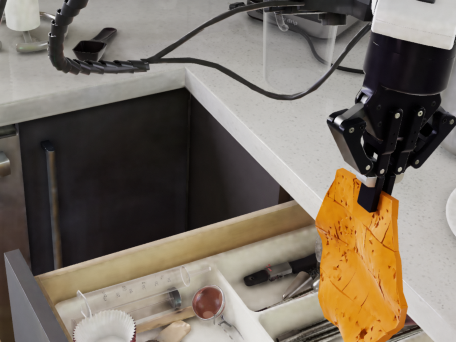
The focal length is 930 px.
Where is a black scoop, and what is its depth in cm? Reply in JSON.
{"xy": [80, 50], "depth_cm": 144.6}
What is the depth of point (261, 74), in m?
1.43
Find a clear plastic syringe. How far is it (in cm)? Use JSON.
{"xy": [107, 299], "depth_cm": 114.6}
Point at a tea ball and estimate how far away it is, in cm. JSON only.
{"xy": [205, 304], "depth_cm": 118.1}
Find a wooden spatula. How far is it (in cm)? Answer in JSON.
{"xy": [149, 325], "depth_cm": 118.5}
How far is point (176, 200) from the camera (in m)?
1.60
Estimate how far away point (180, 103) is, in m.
1.50
